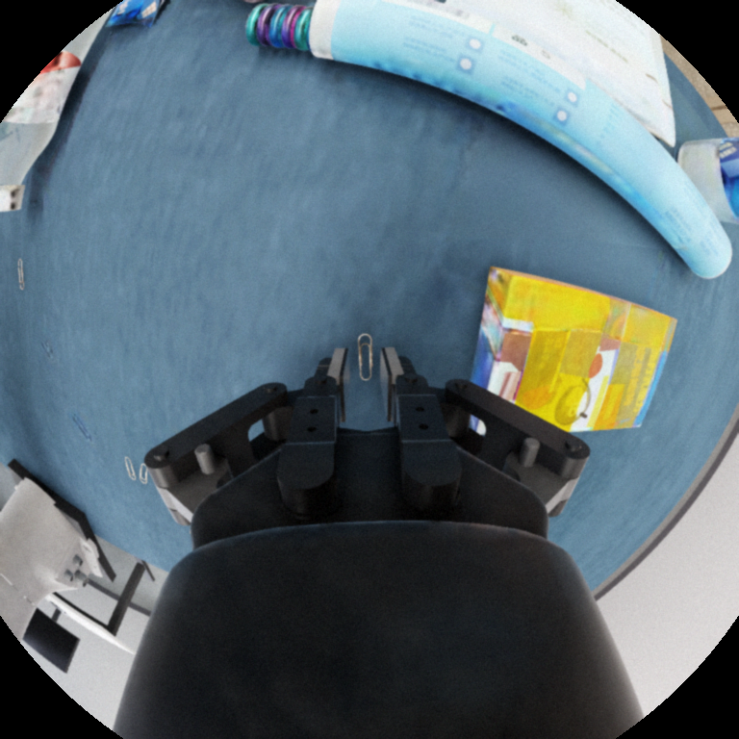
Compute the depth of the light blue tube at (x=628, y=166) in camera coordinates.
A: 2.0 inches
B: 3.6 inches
B: 3.6 inches
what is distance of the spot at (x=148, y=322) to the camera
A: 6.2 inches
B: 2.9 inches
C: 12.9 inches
A: 6.2 inches
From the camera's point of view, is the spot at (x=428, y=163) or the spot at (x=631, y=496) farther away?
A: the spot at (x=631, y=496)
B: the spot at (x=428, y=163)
A: the spot at (x=631, y=496)
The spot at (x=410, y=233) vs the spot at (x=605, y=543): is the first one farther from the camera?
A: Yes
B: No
B: No
